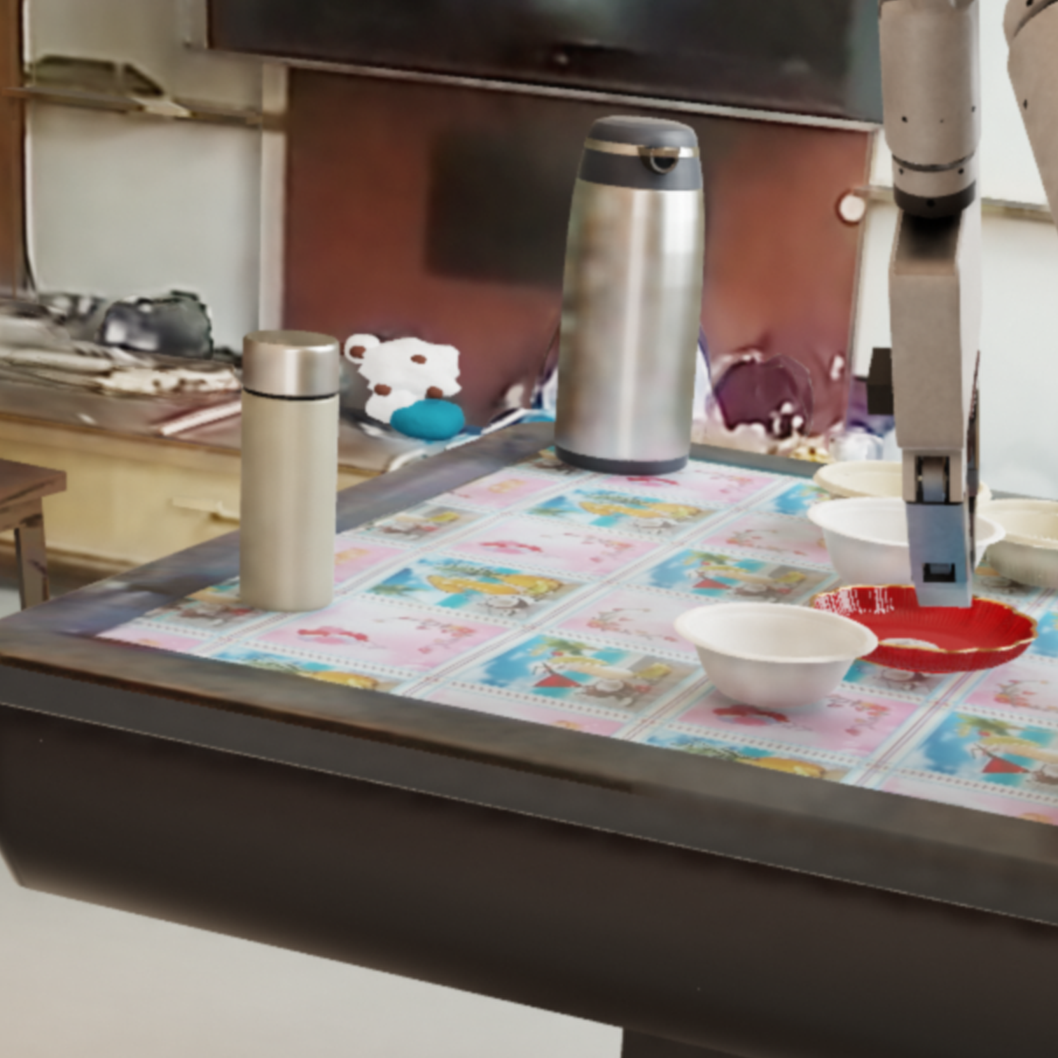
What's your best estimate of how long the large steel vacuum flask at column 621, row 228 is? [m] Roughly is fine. 0.3
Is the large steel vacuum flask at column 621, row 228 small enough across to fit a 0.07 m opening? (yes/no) no
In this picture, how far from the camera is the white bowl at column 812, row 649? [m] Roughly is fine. 1.6
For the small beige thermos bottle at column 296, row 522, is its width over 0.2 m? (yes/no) no
